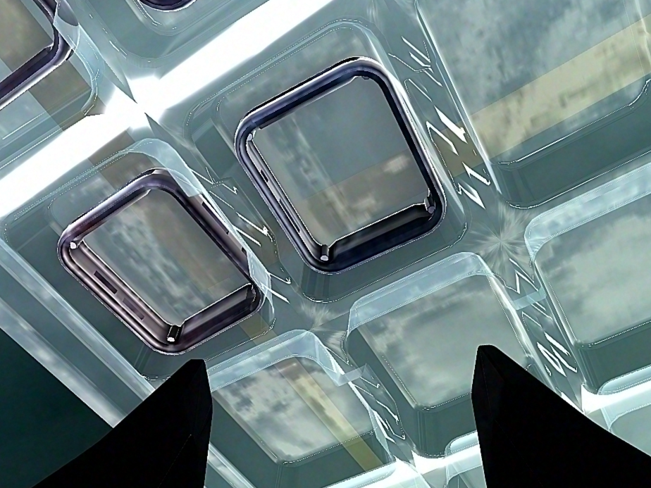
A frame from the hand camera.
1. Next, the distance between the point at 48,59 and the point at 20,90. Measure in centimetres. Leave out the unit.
1.0
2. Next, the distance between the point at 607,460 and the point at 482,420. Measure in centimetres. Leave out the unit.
4.1
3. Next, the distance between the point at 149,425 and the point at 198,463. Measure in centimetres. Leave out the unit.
2.5
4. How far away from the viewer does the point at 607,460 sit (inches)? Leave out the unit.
2.7
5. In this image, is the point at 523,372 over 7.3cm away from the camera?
Yep.
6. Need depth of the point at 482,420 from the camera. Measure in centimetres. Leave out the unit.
10.8
